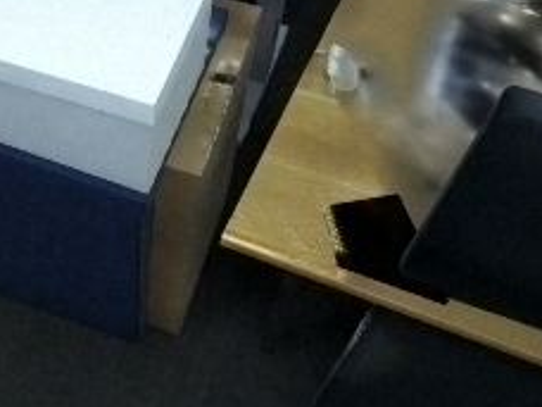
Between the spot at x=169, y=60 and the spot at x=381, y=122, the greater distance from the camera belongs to the spot at x=381, y=122.
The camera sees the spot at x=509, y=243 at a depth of 1.20 m.
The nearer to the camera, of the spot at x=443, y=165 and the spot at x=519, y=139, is the spot at x=519, y=139.
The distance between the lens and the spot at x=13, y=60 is 1.19 m.
